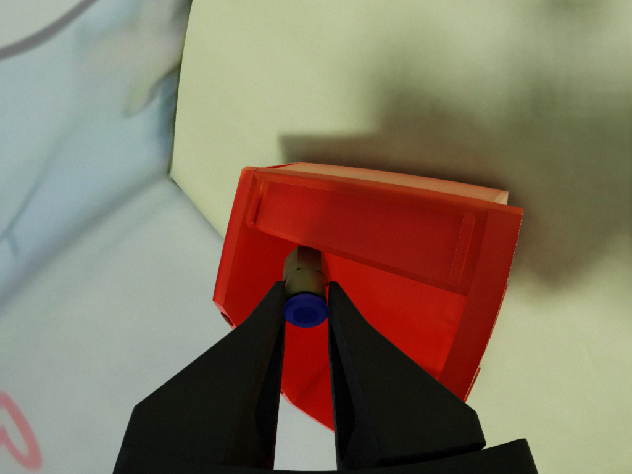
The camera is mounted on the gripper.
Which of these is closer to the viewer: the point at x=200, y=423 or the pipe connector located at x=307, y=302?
The point at x=200, y=423
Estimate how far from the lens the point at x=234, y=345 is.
0.066 meters
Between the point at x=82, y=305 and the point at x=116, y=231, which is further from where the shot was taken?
The point at x=116, y=231
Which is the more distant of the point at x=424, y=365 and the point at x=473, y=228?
The point at x=424, y=365
